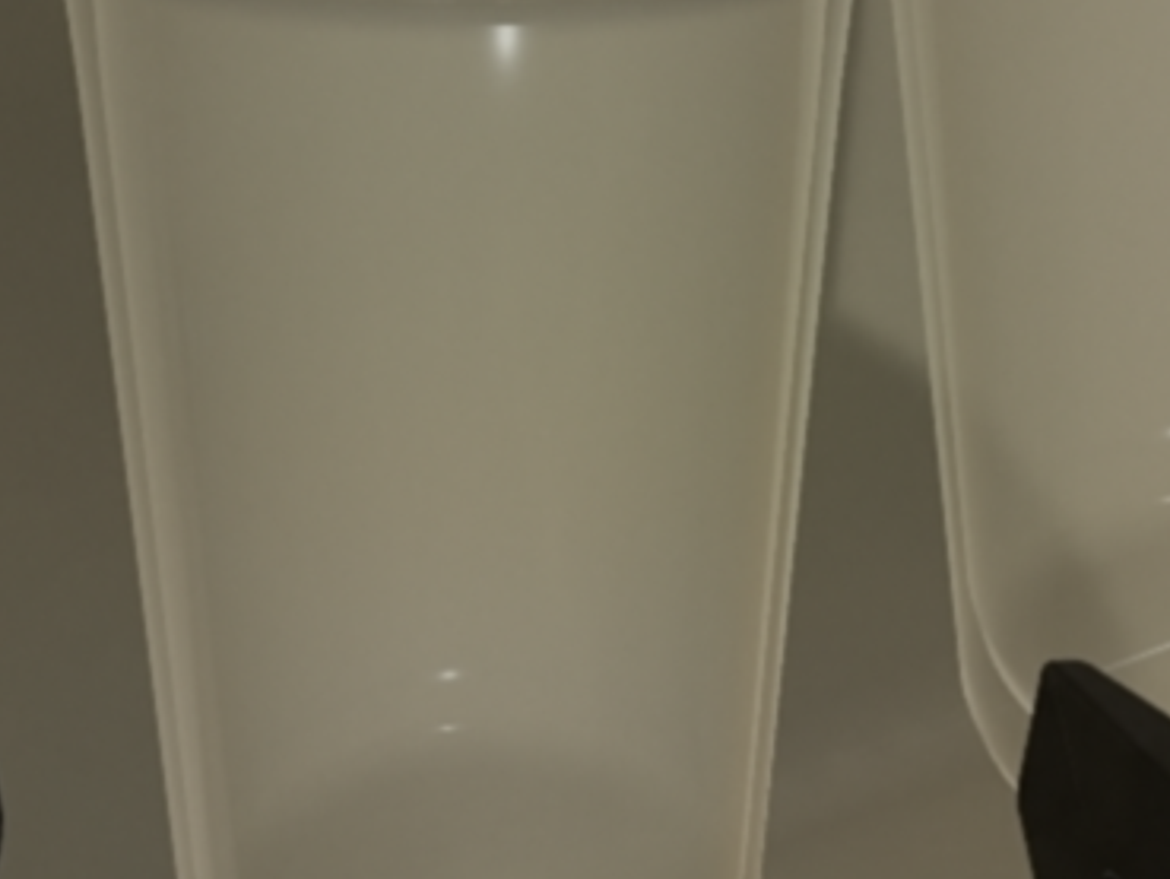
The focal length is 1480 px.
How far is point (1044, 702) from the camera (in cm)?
10.6
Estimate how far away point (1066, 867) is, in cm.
10.2
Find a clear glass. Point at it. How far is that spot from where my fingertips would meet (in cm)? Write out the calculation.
Where the fingertips would meet: pixel (515, 742), depth ≈ 10.9 cm
Clear glass: pixel (537, 623), depth ≈ 11.2 cm
Ahead = object depth - fingertip depth = 11.2 - 10.9 = 0.3 cm
Right of the fingertips ≈ 0.1 cm
Down from the fingertips ≈ -0.8 cm
Straight-line distance = sqrt(ahead^2 + right^2 + down^2) = sqrt(0.3^2 + 0.1^2 + (-0.8)^2) = 0.9 cm
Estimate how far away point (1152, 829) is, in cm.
8.9
